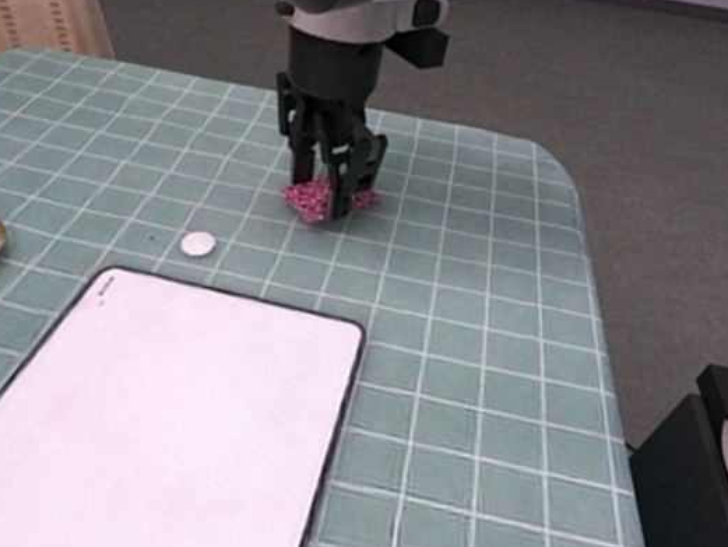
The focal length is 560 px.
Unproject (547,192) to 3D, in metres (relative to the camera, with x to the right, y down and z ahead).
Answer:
(0.205, -0.091, 0.612)

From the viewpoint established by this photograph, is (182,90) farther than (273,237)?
Yes

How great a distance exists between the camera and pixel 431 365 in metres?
0.44

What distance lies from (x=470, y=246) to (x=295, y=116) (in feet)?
0.67

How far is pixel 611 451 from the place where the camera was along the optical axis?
401mm

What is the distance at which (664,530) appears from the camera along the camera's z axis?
1.475 feet

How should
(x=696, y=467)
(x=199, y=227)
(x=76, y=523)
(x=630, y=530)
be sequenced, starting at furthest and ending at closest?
(x=199, y=227), (x=696, y=467), (x=630, y=530), (x=76, y=523)

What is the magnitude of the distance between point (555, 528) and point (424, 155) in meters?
0.41

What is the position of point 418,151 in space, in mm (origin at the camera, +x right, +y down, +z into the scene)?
(65, -142, 643)

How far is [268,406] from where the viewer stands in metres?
0.40

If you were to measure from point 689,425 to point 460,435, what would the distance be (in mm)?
193

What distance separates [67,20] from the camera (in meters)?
0.83

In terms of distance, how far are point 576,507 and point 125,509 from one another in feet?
0.93

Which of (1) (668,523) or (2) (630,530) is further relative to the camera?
(1) (668,523)

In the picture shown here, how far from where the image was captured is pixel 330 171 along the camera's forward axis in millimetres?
481

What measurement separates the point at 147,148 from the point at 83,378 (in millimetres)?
286

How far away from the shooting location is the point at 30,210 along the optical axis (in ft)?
1.69

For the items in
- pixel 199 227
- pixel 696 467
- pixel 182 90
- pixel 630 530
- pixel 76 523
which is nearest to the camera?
pixel 76 523

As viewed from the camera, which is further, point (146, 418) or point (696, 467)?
point (696, 467)

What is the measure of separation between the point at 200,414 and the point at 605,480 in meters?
0.28

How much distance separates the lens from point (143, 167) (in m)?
0.57

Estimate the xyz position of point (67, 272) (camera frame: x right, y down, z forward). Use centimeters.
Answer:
(-24.3, -0.2, 47.1)

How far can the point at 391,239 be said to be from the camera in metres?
0.53
